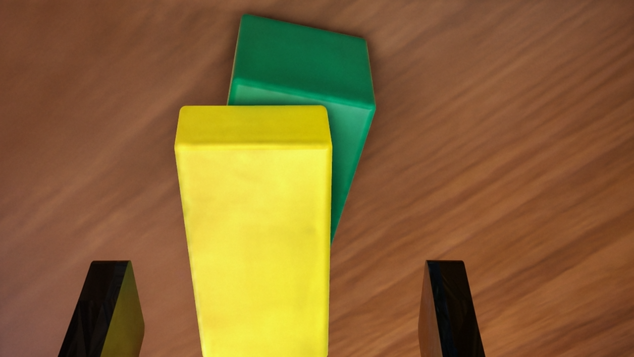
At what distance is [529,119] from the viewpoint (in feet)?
0.61

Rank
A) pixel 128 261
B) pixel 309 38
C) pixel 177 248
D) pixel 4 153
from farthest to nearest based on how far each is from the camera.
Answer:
pixel 177 248
pixel 4 153
pixel 309 38
pixel 128 261

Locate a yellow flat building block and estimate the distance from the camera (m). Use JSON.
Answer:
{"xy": [255, 161], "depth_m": 0.136}

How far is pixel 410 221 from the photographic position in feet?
0.67

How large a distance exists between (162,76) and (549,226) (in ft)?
0.37

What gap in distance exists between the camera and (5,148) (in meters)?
0.19

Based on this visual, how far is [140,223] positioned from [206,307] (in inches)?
2.10

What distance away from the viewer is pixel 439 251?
0.21 metres

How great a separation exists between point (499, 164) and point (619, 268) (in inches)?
2.21

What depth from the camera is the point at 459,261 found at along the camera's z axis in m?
0.14

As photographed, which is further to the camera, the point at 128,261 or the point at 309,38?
the point at 309,38

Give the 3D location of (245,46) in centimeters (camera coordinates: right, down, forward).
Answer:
(-1.5, -2.7, 15.4)

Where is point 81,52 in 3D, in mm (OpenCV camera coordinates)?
(-55, -29, 172)

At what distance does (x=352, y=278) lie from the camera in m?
0.22

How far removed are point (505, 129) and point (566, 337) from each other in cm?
8.5

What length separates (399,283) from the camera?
0.22m

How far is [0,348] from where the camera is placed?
0.23 metres
